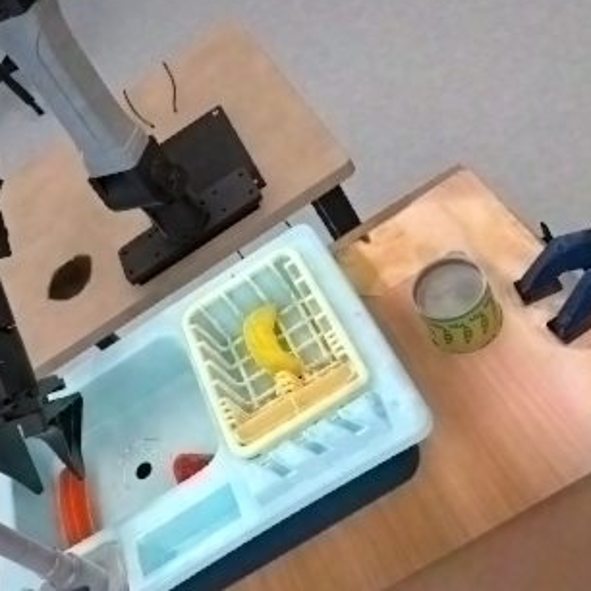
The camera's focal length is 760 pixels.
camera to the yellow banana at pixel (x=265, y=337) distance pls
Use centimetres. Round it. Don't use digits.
Seventy centimetres.

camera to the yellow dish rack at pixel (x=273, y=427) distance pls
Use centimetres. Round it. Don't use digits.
Sixty-one centimetres.

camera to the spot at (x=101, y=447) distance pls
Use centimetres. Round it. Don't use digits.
Seventy-six centimetres.

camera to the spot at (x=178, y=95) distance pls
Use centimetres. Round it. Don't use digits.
One hundred seventeen centimetres.

